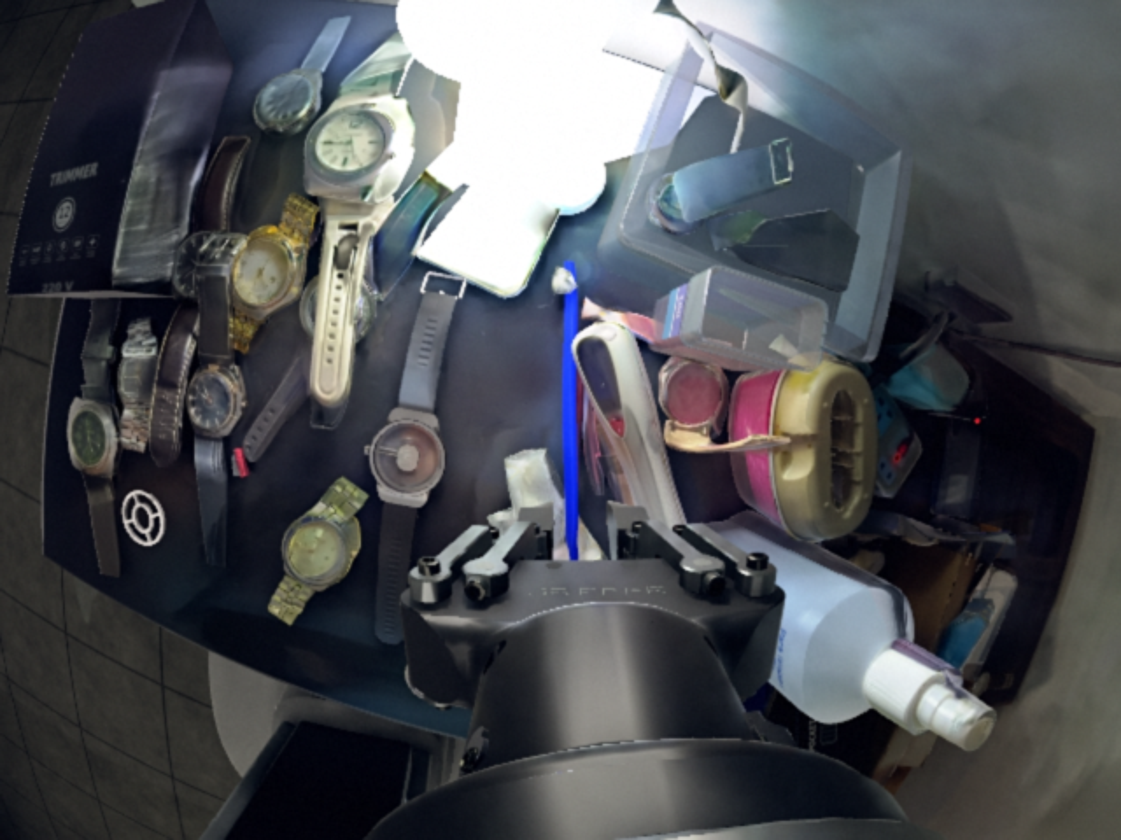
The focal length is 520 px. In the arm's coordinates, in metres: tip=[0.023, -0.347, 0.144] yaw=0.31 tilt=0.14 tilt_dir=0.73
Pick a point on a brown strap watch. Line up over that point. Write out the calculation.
Brown strap watch: at (169, 399)
Spot straight below the gripper: (557, 478)
Offset right in the picture ~ -0.243 m
Offset up in the picture ~ 0.049 m
Picture right, in the arm's axes = (cos(yaw), sin(yaw)) = (cos(0.31), sin(0.31)) = (0.952, 0.305)
Picture up, in the arm's axes = (-sin(yaw), cos(yaw)) = (-0.305, 0.952)
Move = offset right * picture right + offset up * picture up = -0.243 * (0.952, 0.305) + 0.049 * (-0.305, 0.952) = (-0.246, -0.027) m
Target = tip + move = (0.023, -0.347) + (-0.246, -0.027) = (-0.223, -0.374) m
Length of the move = sqrt((-0.246)**2 + (-0.027)**2) = 0.247 m
Lined up before the move (within 0.02 m)? 0.247 >= 0.02, so no
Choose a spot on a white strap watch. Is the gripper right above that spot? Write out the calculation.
White strap watch: at (361, 170)
Spot straight below the gripper: (557, 478)
Offset right in the picture ~ -0.113 m
Offset up in the picture ~ 0.176 m
Picture right, in the arm's axes = (cos(yaw), sin(yaw)) = (cos(0.31), sin(0.31)) = (0.952, 0.305)
Picture up, in the arm's axes = (-sin(yaw), cos(yaw)) = (-0.305, 0.952)
Move = offset right * picture right + offset up * picture up = -0.113 * (0.952, 0.305) + 0.176 * (-0.305, 0.952) = (-0.161, 0.133) m
Target = tip + move = (0.023, -0.347) + (-0.161, 0.133) = (-0.138, -0.214) m
Length of the move = sqrt((-0.161)**2 + 0.133**2) = 0.209 m
Lined up (within 0.02 m)? 0.209 >= 0.02, so no
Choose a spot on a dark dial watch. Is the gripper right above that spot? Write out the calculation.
Dark dial watch: at (212, 420)
Spot straight below the gripper: (557, 478)
Offset right in the picture ~ -0.218 m
Offset up in the picture ~ 0.035 m
Picture right, in the arm's axes = (cos(yaw), sin(yaw)) = (cos(0.31), sin(0.31)) = (0.952, 0.305)
Picture up, in the arm's axes = (-sin(yaw), cos(yaw)) = (-0.305, 0.952)
Move = offset right * picture right + offset up * picture up = -0.218 * (0.952, 0.305) + 0.035 * (-0.305, 0.952) = (-0.218, -0.033) m
Target = tip + move = (0.023, -0.347) + (-0.218, -0.033) = (-0.195, -0.380) m
Length of the move = sqrt((-0.218)**2 + (-0.033)**2) = 0.220 m
Lined up (within 0.02 m)? 0.220 >= 0.02, so no
